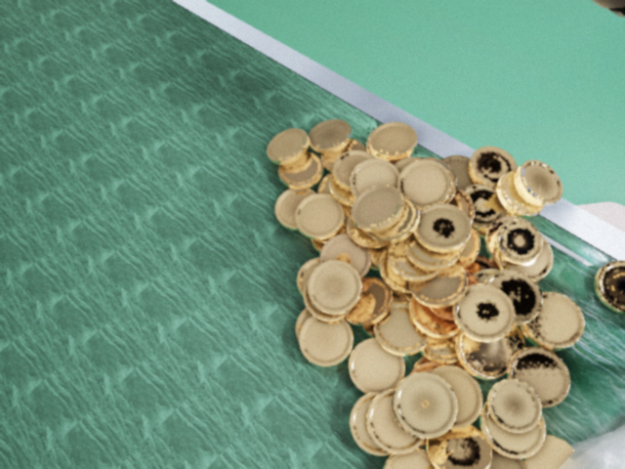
The round flat disc at pixel column 518, row 407 is how far from the camera? Report lengths in centimetres.
=> 54.9 cm
i need the depth for the point at column 423, row 309
Report lengths in centimetres.
=> 60.9 cm
Check: the point at column 511, row 413 nearer than 36 cm to camera? Yes or no?
=> no
How far is the point at column 439, row 371 to the point at column 620, row 220? Report lengths in centimetres.
=> 117.1 cm
I'm checking: the point at column 620, row 220 further than 70 cm from the camera? Yes or no?
=> yes
i need the depth for the round beige disc at pixel column 400, row 343
Report lengths in centimetres.
=> 59.6 cm
Checking: how far is the point at column 439, row 371 from my camera right now? Report lengths in centimetres.
=> 57.6 cm
Need depth of the point at column 427, row 411 from the camera. Report lengths in centimetres.
=> 53.9 cm
